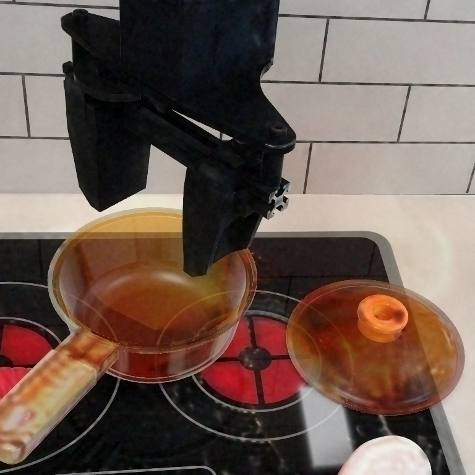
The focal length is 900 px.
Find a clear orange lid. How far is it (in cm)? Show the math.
Location: (371, 360)
Opposite edges: (288, 323), (462, 371)
Size in the image = sqrt((462 - 288)**2 + (371 - 323)**2) = 180 px
Physical size ~ 8.4 cm
Depth = focal length * physical size / size in the image = 900 * 8.4 / 180 = 42.0 cm
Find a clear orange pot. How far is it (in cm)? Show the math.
Location: (109, 271)
Opposite edges: (64, 240), (136, 382)
Size in the image = sqrt((136 - 64)**2 + (382 - 240)**2) = 159 px
Physical size ~ 7.3 cm
Depth = focal length * physical size / size in the image = 900 * 7.3 / 159 = 41.3 cm
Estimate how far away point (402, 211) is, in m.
0.52
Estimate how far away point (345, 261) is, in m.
0.47
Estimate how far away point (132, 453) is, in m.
0.36
